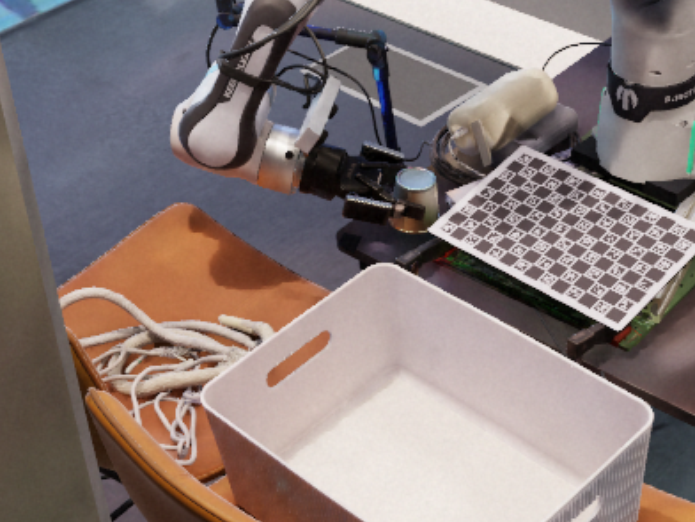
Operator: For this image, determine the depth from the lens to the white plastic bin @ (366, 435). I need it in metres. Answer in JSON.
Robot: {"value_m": 1.64}
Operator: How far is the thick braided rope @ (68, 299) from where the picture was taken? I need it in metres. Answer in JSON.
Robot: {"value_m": 1.79}
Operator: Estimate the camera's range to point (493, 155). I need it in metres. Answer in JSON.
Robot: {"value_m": 2.02}
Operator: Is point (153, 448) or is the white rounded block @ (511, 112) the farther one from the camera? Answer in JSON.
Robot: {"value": "white rounded block @ (511, 112)"}
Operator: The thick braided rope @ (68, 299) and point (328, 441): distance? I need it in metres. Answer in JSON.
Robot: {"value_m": 0.40}
